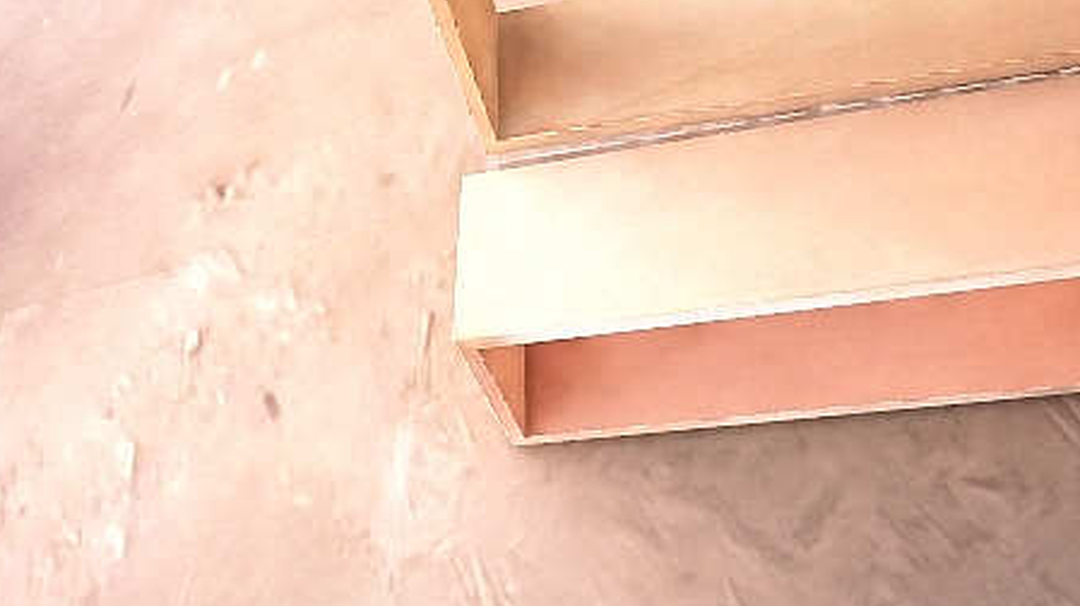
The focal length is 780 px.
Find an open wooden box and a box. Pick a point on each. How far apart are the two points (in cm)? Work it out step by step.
Open wooden box: pixel (693, 34), depth ≈ 50.1 cm
Box: pixel (989, 275), depth ≈ 37.3 cm
Difference across the image ≈ 19.9 cm
Depth difference = 50.1 - 37.3 = 12.8 cm
Distance = √(difference across the image² + depth difference²) = √(19.9² + 12.8²) = 23.7 cm
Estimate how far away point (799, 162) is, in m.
0.44
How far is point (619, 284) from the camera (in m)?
0.42
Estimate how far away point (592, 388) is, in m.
0.54
